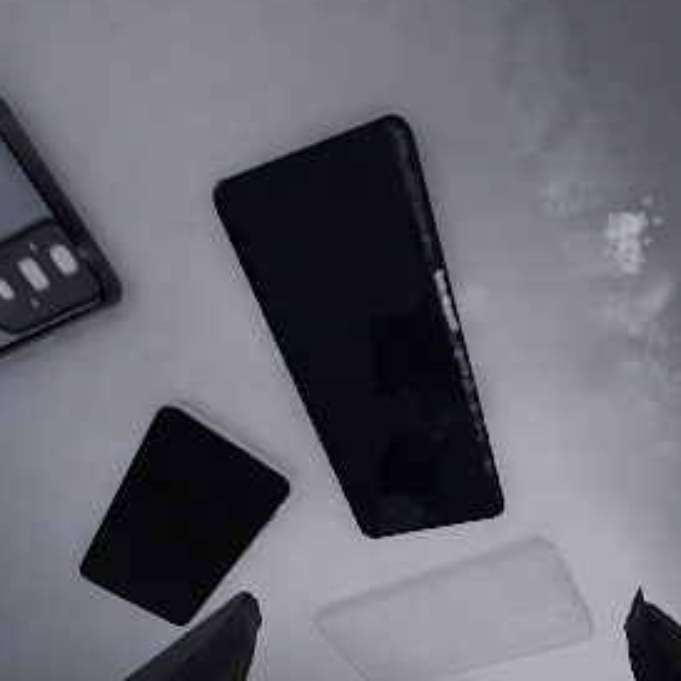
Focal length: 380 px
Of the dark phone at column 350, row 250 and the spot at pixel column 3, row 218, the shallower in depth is the dark phone at column 350, row 250.
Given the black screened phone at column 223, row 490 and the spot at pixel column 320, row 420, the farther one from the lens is the black screened phone at column 223, row 490.
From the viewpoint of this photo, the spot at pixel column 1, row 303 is 0.210 m away.
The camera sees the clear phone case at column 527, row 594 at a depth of 0.160 m.
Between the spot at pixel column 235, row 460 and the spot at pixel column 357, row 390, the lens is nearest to the spot at pixel column 357, row 390.
